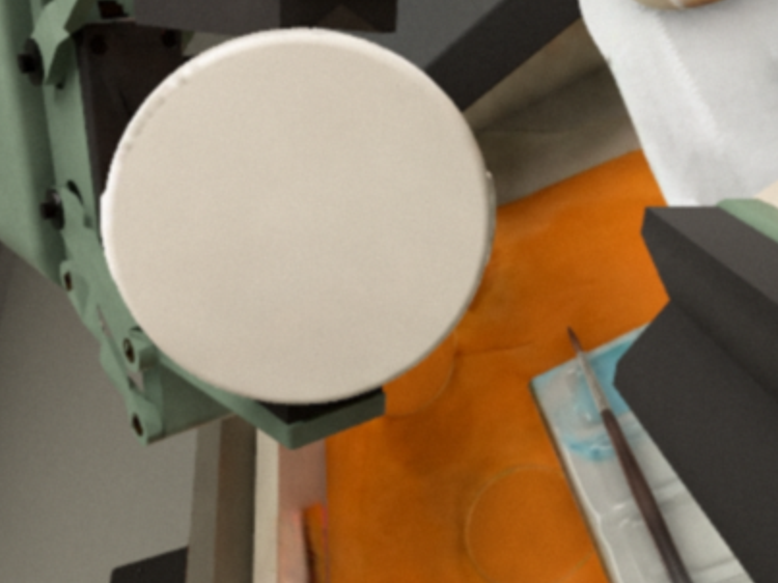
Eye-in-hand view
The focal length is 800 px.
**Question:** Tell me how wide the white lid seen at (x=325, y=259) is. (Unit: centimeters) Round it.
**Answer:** 6 cm

